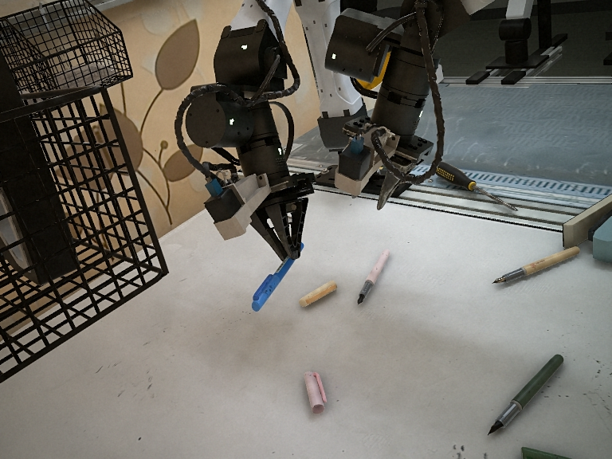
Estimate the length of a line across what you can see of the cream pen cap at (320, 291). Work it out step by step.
Physical size: about 5.7 cm
Edge pixels: (299, 304), (335, 283)
Apparent size = sqrt((335 - 299)^2 + (304 - 283)^2) = 42 px
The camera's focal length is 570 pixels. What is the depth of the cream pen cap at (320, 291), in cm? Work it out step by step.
Distance = focal length * physical size / apparent size = 570 * 5.7 / 42 = 77.4 cm
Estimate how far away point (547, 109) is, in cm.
113.9
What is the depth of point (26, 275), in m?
0.276
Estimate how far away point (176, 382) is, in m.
0.702
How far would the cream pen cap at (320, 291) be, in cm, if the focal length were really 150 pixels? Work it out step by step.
Distance = focal length * physical size / apparent size = 150 * 5.7 / 42 = 20.4 cm
